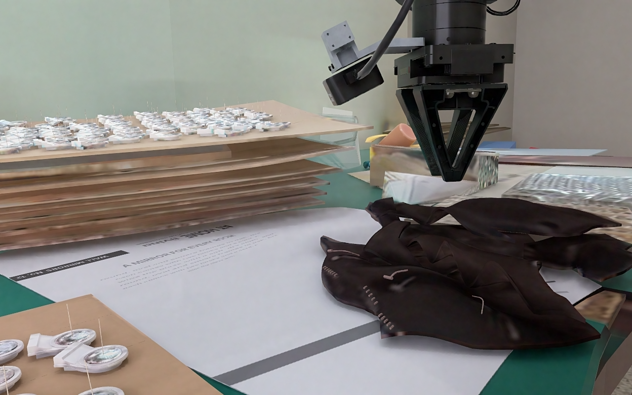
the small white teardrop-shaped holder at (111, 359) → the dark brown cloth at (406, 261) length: 18.6 centimeters
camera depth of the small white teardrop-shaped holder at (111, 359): 21.7 centimeters
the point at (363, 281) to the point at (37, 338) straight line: 17.3 centimeters
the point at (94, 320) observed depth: 27.7 centimeters
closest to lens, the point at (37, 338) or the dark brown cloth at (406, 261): The point at (37, 338)
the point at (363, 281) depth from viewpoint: 28.8 centimeters
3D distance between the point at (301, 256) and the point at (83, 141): 22.1 centimeters
